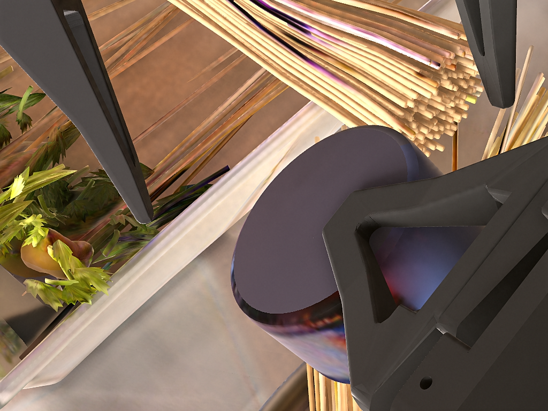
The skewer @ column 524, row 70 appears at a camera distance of 53.5 cm.
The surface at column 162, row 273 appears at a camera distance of 50.2 cm.
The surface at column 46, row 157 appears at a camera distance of 51.4 cm.
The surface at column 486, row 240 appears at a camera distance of 20.3 cm.
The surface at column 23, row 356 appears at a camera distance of 49.0 cm.
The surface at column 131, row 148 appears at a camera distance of 29.3 cm.
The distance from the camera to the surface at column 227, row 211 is 51.4 cm.
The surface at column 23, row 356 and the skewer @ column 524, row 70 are 28.2 cm apart.
